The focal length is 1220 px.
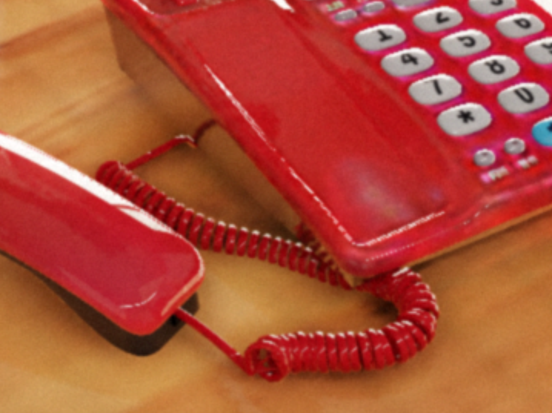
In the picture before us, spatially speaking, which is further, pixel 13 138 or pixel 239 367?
pixel 13 138

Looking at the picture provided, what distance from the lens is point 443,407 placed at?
1.327 feet

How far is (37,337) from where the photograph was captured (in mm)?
427

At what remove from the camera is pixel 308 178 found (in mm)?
446

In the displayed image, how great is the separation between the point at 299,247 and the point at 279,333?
4.1 centimetres

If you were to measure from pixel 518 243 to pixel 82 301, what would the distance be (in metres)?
0.17

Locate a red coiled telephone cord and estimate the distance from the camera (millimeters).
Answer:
[414,315], 417 millimeters

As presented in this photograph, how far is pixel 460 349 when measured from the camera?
1.398 feet

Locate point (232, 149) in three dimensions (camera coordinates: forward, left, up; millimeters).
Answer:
(472, 17, 22)

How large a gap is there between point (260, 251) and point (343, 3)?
12.0 centimetres

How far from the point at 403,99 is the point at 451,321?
3.57 inches

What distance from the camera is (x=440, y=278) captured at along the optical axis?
0.46m

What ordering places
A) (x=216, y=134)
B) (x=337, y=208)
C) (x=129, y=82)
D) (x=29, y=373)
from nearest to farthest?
(x=29, y=373)
(x=337, y=208)
(x=216, y=134)
(x=129, y=82)

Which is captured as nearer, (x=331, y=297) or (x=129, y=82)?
(x=331, y=297)

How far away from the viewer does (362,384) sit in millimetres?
412

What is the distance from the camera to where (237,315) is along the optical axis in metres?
0.44

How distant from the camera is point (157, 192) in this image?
472mm

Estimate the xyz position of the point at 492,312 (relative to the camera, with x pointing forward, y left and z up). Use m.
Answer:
(0.441, -0.078, -0.038)
